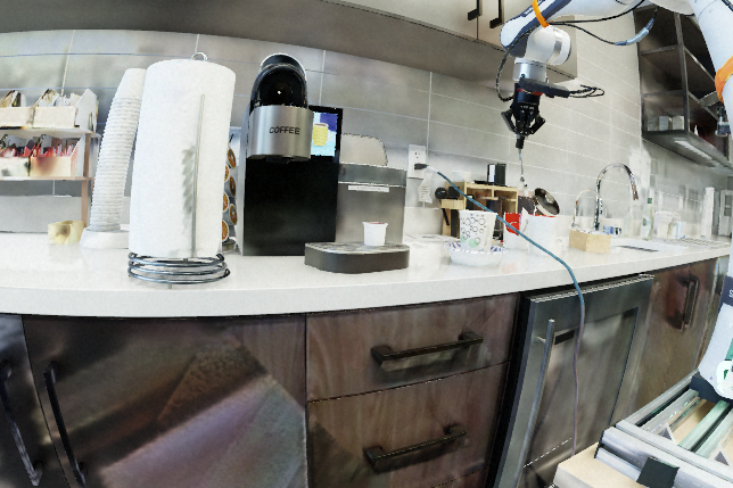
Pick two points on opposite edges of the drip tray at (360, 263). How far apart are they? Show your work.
Real size ~ 20.2 cm
Edge pixels: (305, 259), (409, 263)
Size in the image = sqrt((409 - 305)**2 + (263 - 259)**2) = 104 px
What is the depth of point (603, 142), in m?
1.85
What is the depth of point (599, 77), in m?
1.80
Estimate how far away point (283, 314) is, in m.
0.57
